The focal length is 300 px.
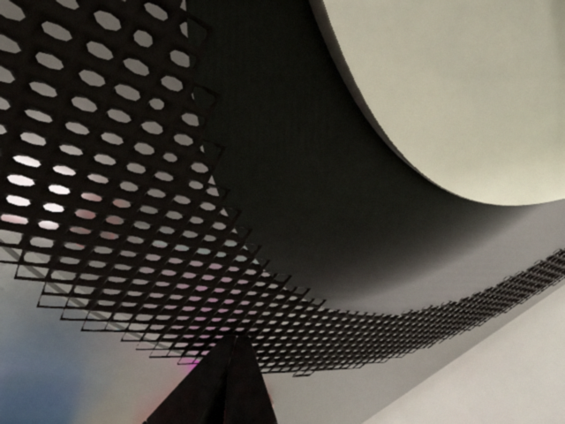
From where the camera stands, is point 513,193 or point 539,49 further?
point 513,193

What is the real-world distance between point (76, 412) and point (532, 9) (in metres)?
0.387

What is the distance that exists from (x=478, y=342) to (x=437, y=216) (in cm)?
59.2

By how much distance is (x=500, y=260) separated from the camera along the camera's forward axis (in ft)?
0.421

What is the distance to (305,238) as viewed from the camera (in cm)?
8.1

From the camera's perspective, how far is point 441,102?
6.1 cm

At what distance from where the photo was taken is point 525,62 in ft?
0.203

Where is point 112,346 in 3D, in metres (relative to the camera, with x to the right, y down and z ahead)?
(-0.132, 0.105, 0.234)

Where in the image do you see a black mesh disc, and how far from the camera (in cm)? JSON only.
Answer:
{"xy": [342, 199], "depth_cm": 7.7}

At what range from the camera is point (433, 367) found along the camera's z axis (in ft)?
1.799

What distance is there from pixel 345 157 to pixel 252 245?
0.031m

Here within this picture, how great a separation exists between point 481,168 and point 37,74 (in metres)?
0.094

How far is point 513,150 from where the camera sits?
3.06 inches

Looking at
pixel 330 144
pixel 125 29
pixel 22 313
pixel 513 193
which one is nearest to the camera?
pixel 125 29

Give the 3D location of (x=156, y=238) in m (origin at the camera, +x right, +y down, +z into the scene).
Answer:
(-0.027, 0.006, 0.065)

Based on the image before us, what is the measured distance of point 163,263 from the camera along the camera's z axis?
70 millimetres

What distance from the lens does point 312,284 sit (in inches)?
3.75

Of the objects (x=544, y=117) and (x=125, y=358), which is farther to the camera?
(x=125, y=358)
